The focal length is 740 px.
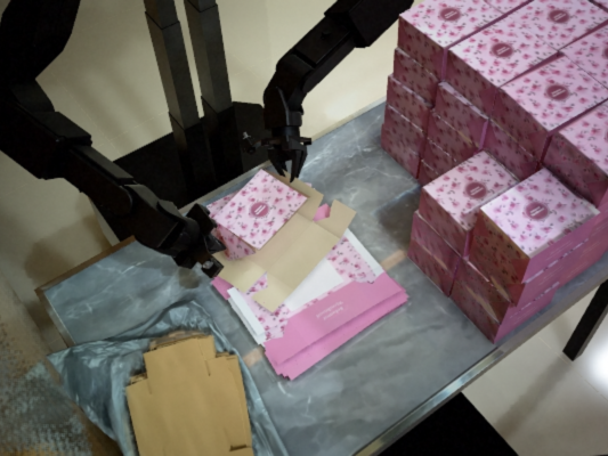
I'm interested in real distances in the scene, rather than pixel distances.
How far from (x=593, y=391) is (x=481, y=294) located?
96.9 centimetres

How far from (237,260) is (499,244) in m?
0.512

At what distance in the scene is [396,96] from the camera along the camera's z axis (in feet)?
4.694

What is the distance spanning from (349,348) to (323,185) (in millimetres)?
378

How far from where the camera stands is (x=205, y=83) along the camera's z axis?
1.799 meters

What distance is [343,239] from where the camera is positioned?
1.438 meters

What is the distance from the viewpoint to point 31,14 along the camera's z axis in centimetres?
120.3

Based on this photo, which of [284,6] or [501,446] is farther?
[284,6]

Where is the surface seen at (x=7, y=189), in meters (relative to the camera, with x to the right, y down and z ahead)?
(-0.997, -0.128, 2.498)

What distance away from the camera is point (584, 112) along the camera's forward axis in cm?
115.6

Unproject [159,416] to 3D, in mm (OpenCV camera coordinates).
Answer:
(-240, 313, 1226)

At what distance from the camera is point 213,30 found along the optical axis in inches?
64.99

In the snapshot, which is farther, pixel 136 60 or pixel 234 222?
pixel 136 60

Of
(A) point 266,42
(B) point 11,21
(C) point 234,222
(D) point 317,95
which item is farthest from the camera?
(A) point 266,42

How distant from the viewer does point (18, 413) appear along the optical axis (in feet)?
1.352

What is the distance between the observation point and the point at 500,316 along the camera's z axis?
124.4 centimetres

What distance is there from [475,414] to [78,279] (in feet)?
2.757
